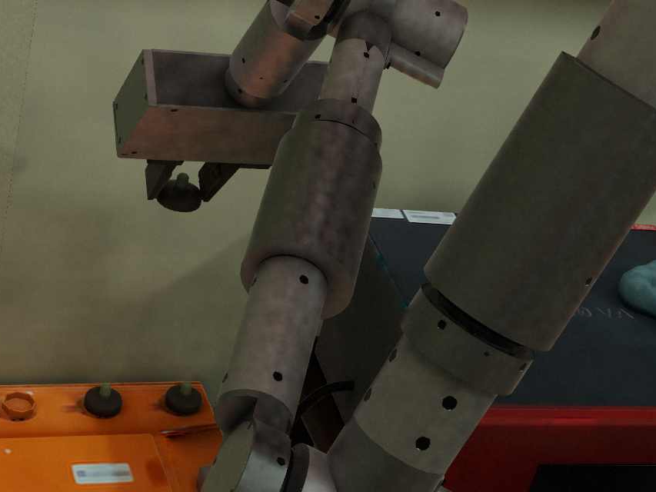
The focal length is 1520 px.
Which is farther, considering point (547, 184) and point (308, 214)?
point (308, 214)

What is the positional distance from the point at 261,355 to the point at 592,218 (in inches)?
6.98

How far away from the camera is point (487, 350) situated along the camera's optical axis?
2.127ft

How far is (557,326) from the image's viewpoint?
653 mm

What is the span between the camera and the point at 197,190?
1186 mm

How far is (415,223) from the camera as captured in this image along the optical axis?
133.5 cm

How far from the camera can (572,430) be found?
3.714 feet

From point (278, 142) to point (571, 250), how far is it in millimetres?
479

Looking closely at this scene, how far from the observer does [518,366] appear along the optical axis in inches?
25.94

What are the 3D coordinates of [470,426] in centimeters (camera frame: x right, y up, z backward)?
(6.3, -8.0, -67.2)

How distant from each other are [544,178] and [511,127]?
797mm

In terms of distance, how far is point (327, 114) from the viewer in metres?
0.83

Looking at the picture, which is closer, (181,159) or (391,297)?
(181,159)

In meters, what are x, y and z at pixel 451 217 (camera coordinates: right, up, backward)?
(0.111, 0.026, -1.361)

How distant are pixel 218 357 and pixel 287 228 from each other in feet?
2.32

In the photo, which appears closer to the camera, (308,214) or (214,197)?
(308,214)

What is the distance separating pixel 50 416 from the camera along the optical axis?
1362 mm
